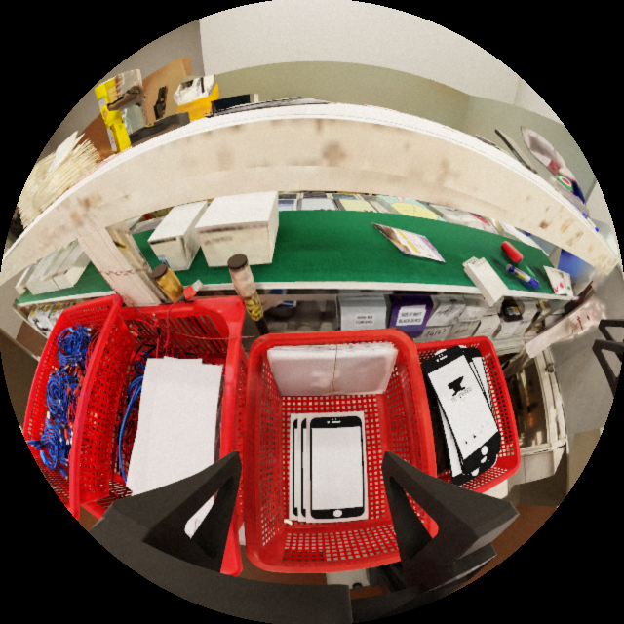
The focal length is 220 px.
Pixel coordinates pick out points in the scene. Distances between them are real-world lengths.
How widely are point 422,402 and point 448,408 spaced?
3.4 centimetres

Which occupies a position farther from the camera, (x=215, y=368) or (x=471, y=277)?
(x=471, y=277)

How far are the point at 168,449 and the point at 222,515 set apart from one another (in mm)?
137

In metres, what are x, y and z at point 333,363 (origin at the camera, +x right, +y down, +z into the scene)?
(0.028, 0.065, 0.267)

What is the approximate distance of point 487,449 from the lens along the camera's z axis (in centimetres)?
15.9

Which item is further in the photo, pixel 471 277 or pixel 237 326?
pixel 471 277

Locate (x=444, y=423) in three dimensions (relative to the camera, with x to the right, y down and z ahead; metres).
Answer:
(0.150, 0.126, 0.191)

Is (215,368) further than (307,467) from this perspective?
No

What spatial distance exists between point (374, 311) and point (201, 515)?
1.109 ft

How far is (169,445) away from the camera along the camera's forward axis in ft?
0.500

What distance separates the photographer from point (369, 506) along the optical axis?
208 mm

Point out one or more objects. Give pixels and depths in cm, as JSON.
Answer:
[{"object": "card", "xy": [409, 240], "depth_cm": 30.1}, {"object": "red cable basket", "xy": [114, 314], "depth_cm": 18.6}, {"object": "screen protector", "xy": [335, 433], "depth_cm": 26.0}]

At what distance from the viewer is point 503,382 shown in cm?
22.7

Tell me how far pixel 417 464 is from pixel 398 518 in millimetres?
164

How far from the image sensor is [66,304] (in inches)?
10.95

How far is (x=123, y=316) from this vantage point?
238 millimetres

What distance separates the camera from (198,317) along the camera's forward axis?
0.251 m

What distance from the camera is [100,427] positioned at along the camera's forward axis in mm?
144
